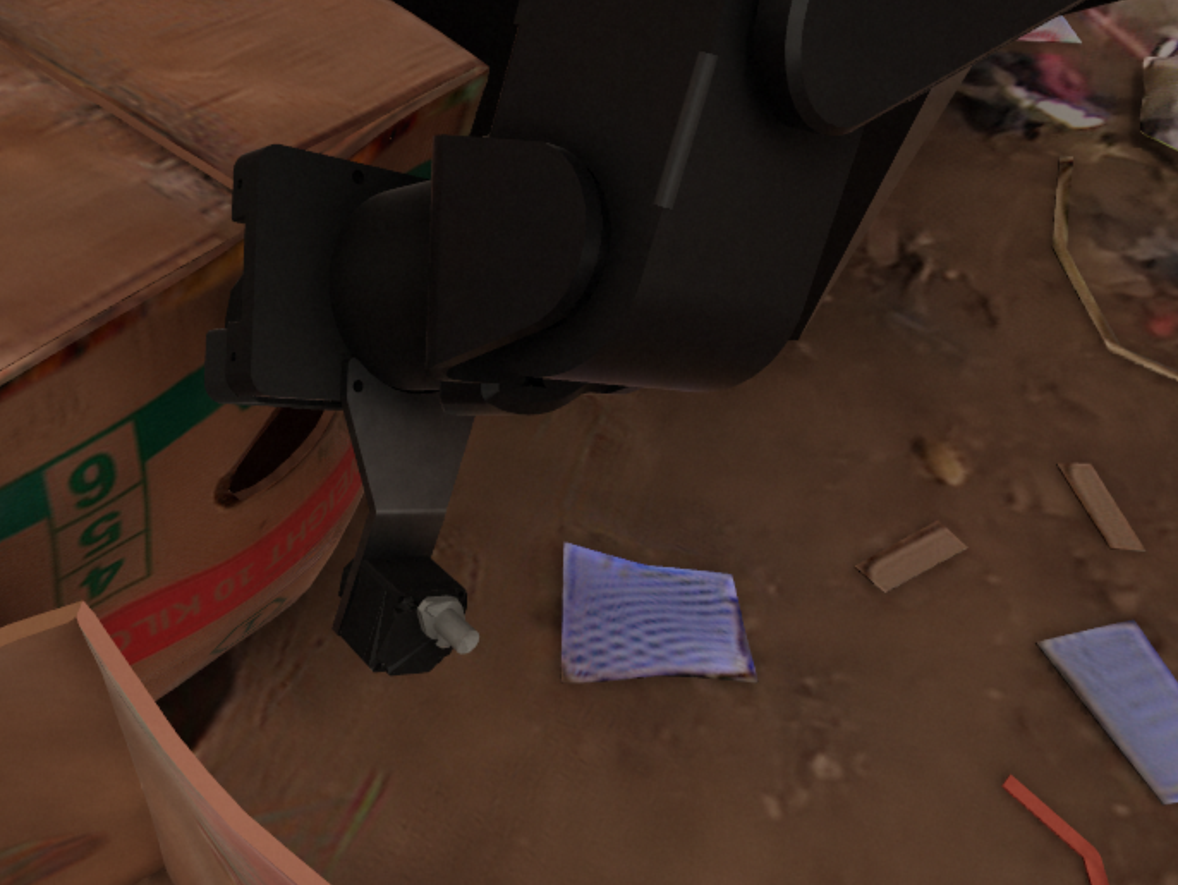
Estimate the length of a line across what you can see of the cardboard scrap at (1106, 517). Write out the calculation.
True span ≈ 6.5 cm
Opposite edges: (1073, 464), (1127, 549)
Span in pixels = sqrt((1127 - 1073)^2 + (549 - 464)^2) = 101 px
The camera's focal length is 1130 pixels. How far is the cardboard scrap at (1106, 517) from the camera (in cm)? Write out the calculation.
Distance from the camera = focal length * true span / span in pixels = 1130 * 6.5 / 101 = 72.7 cm
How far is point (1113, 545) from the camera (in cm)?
69.9
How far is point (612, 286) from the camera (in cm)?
22.4
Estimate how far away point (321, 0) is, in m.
0.493
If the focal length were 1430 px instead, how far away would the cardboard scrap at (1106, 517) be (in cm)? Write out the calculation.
Distance from the camera = focal length * true span / span in pixels = 1430 * 6.5 / 101 = 92.0 cm
